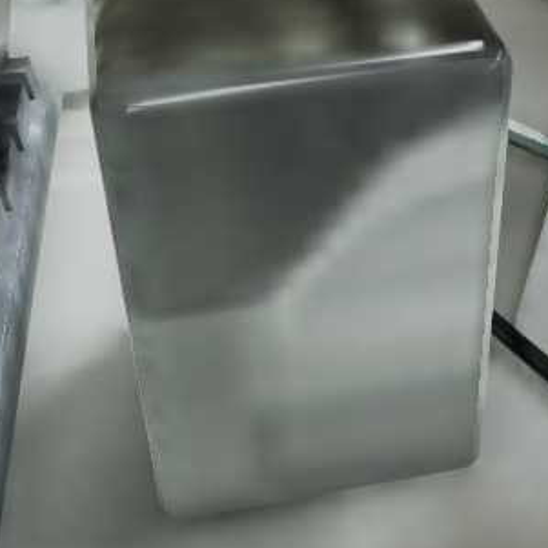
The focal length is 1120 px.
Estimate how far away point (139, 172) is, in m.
0.15
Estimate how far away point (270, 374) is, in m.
0.18
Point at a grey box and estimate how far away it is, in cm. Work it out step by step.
Location: (334, 150)
Edges: (109, 225), (502, 192)
Apparent span = √((502 - 109)² + (225 - 192)²) = 394 px
Physical span ≈ 5.8 cm
Distance = focal length × physical span / apparent span = 1120 × 5.8 / 394 = 16.5 cm
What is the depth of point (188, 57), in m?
0.15
